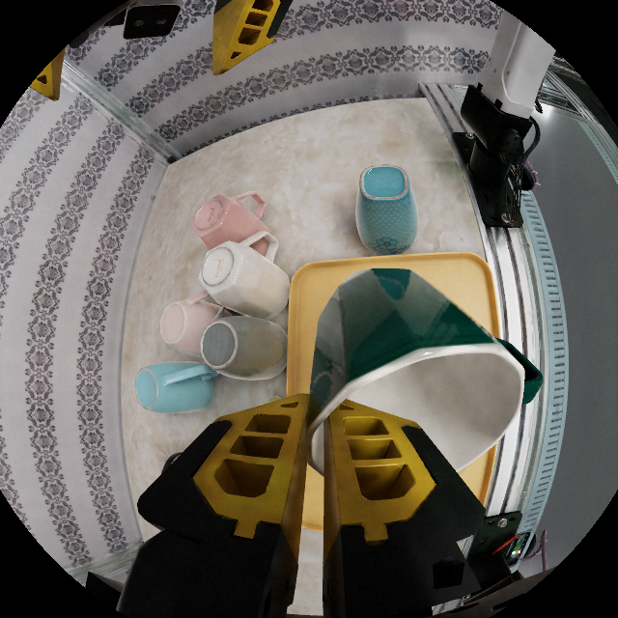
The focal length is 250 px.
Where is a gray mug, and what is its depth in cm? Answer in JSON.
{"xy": [258, 342], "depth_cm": 25.8}
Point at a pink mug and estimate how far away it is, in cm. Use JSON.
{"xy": [239, 220], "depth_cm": 28.7}
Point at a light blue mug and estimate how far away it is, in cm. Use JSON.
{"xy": [170, 380], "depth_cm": 27.5}
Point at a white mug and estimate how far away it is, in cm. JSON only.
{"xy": [245, 291], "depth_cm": 26.0}
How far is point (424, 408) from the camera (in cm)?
12.1
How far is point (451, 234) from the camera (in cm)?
28.6
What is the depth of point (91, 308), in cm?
41.1
